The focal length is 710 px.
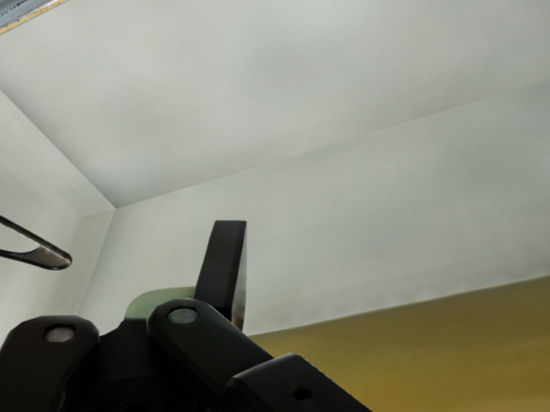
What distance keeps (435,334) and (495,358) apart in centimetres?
13.3

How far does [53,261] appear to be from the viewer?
0.725m

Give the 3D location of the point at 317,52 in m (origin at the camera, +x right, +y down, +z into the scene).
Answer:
(0.121, -0.441, 2.031)

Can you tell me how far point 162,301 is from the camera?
128 mm

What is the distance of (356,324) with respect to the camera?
1.559m

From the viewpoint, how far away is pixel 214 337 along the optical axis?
0.353 feet

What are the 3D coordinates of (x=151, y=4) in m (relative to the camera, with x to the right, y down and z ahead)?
(-0.346, -0.567, 1.972)

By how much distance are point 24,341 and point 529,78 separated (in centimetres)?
208.5

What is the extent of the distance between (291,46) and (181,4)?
331mm

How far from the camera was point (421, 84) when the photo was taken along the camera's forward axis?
2.073 meters

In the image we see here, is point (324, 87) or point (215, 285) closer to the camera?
point (215, 285)

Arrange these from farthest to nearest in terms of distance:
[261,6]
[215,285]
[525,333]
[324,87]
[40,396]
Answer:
[324,87] > [261,6] > [525,333] > [215,285] > [40,396]

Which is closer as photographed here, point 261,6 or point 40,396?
point 40,396

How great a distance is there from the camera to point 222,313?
4.76 inches

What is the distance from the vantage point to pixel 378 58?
2.020 m

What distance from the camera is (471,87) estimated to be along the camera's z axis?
2.059 m

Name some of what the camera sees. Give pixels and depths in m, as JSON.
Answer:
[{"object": "black clothes hanger", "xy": [54, 261], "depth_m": 0.725}]

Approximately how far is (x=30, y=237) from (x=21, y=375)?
61.1 cm
